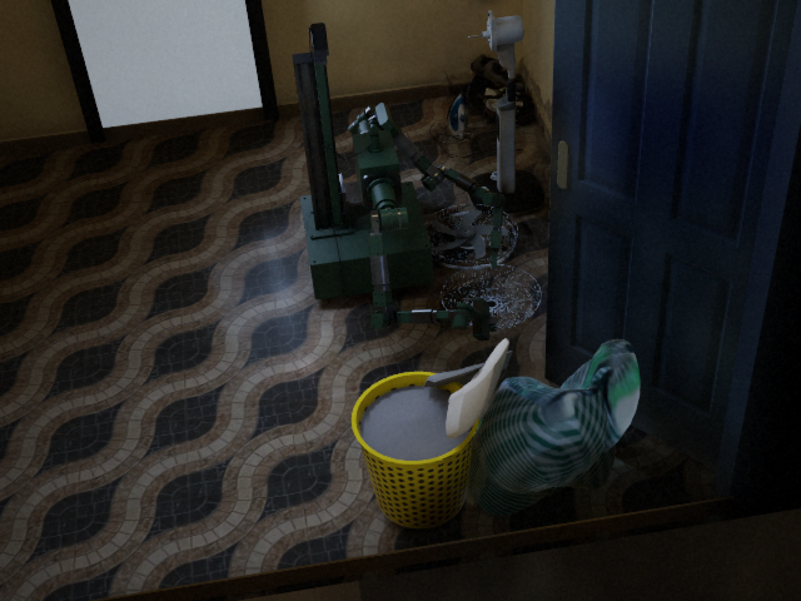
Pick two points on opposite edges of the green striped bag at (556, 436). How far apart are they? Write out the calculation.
Actual span ≈ 38.5 cm
Edges: (536, 379), (576, 488)
Span in the image = √((576 − 536)² + (488 − 379)²) = 116 px
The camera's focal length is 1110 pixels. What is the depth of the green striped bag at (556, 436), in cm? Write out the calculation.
Depth = focal length × actual span ÷ span in the image = 1110 × 38.5 ÷ 116 = 368.4 cm
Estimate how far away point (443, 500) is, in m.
3.748
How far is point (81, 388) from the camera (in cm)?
449.8
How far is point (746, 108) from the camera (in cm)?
308.0
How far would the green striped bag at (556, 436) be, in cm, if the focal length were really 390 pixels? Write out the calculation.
Depth = focal length × actual span ÷ span in the image = 390 × 38.5 ÷ 116 = 129.4 cm
